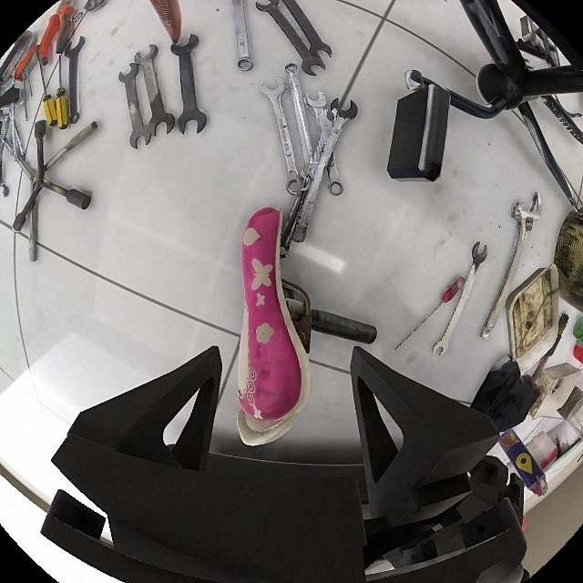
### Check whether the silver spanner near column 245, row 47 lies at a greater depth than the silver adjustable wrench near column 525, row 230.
No.

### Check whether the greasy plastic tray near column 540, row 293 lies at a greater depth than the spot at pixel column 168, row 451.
Yes.

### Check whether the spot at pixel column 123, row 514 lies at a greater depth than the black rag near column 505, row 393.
No.

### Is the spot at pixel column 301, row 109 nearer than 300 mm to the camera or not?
Yes.

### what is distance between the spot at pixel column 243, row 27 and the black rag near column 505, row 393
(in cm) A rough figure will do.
About 62 cm.

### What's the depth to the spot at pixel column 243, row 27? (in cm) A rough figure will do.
About 16 cm.

